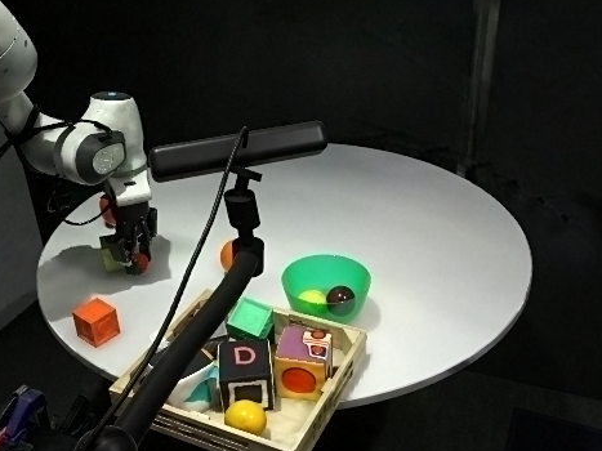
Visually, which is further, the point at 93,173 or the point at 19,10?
the point at 19,10

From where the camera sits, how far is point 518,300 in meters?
1.29

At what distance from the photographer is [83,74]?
2171 mm

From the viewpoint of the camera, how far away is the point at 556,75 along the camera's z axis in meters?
1.71

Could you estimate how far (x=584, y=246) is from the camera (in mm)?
1890

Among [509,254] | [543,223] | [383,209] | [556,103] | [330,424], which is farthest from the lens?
[330,424]

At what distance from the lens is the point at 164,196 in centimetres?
168.1

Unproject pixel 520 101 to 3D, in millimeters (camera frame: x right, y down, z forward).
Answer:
(528, -300, 1765)

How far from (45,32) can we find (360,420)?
4.888 ft

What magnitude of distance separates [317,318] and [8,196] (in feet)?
5.22

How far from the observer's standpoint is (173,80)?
207.1 centimetres

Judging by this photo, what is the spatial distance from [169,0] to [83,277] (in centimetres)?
91.8

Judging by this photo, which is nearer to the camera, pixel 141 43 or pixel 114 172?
pixel 114 172

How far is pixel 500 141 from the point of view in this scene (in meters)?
1.83

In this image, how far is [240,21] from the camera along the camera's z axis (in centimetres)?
191.1

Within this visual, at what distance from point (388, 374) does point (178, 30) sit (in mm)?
1253

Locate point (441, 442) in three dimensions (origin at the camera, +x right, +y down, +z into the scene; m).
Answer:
(0.386, 0.599, 1.980)

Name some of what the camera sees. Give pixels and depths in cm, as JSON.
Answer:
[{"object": "orange cube", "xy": [98, 316], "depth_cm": 119.1}, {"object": "green block", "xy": [255, 326], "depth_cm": 108.8}, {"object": "picture block", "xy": [312, 351], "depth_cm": 105.0}]
